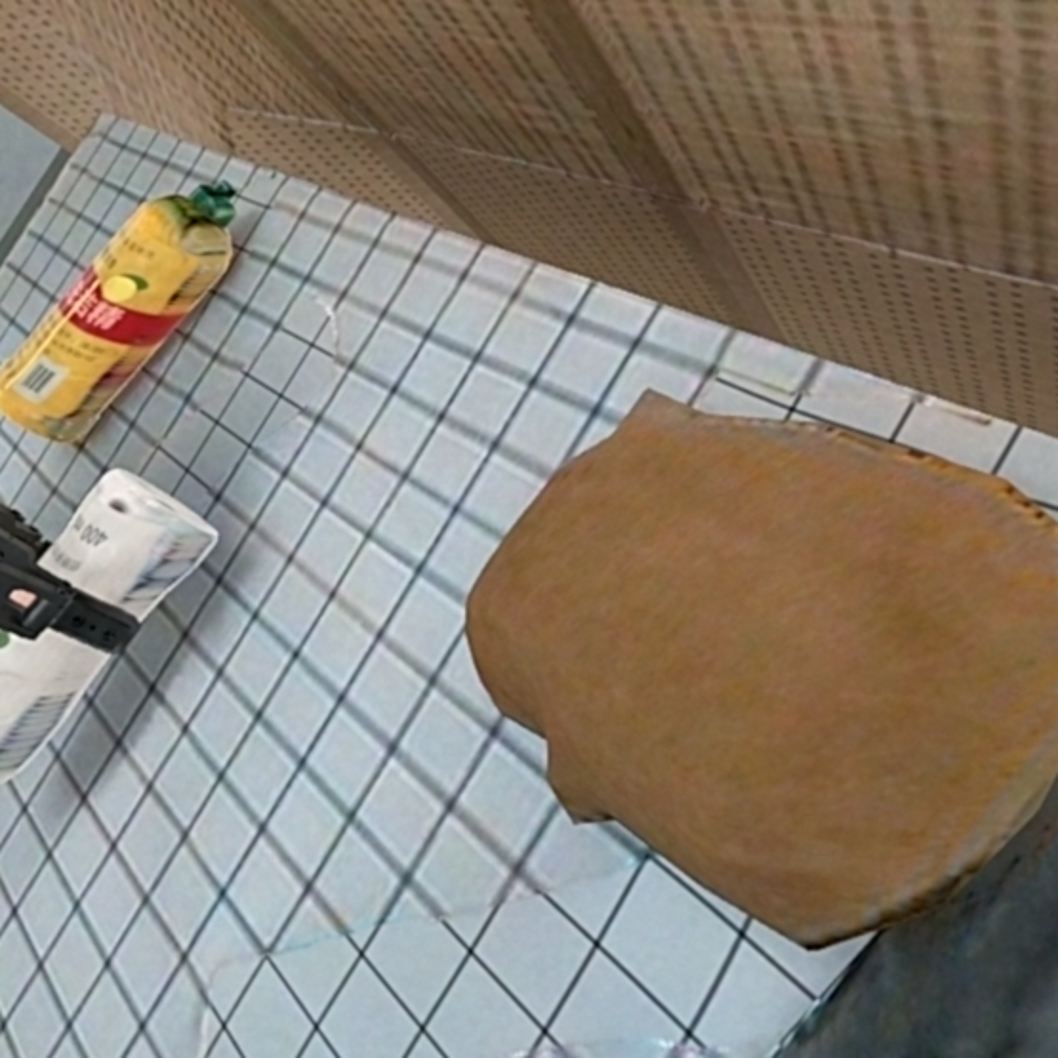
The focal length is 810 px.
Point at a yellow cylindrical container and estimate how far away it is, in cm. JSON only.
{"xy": [155, 258], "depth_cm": 56.3}
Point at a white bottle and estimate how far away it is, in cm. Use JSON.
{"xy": [12, 702], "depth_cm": 40.7}
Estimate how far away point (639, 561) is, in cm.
27.2
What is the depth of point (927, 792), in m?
0.228
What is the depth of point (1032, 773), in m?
0.230
